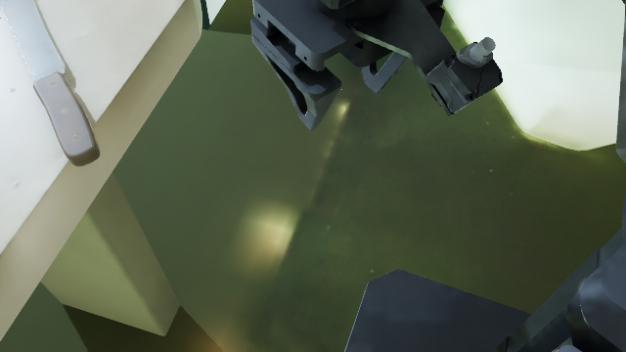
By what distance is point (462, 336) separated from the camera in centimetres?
126.6

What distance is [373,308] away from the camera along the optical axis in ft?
4.27

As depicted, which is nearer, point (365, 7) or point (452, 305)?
point (365, 7)

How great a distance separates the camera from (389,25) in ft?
0.97

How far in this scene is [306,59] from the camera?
300 mm

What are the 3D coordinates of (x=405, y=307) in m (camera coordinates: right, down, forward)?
(0.223, 0.317, 1.304)

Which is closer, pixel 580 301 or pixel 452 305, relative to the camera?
pixel 580 301

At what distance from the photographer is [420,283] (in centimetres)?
134.1

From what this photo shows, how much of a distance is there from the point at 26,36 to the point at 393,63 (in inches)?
16.65

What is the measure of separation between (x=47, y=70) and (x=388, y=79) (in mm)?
363

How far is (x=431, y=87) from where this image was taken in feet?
0.93

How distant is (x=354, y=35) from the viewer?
29.6cm

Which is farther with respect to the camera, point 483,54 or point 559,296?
point 559,296

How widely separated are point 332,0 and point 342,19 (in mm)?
30

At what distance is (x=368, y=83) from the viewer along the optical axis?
0.41 metres

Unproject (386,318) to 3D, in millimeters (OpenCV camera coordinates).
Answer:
(176, 338, 1288)

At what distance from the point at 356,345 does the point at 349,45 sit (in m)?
1.06
